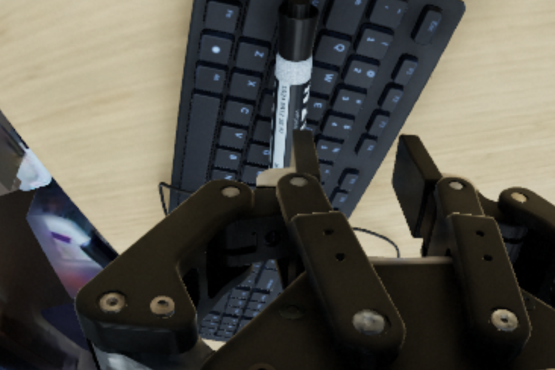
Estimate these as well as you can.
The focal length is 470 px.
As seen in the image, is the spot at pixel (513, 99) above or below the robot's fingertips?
Above.
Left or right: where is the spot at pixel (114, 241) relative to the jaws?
Left.
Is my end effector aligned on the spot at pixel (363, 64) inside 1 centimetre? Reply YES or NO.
NO.
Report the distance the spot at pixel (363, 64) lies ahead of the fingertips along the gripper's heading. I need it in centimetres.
6.9 centimetres.
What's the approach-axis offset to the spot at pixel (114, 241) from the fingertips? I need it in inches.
6.6 inches.
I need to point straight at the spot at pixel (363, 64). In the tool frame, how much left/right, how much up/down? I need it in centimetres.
1.4 centimetres right, 1.6 centimetres up.
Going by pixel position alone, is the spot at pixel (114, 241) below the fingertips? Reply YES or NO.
YES.
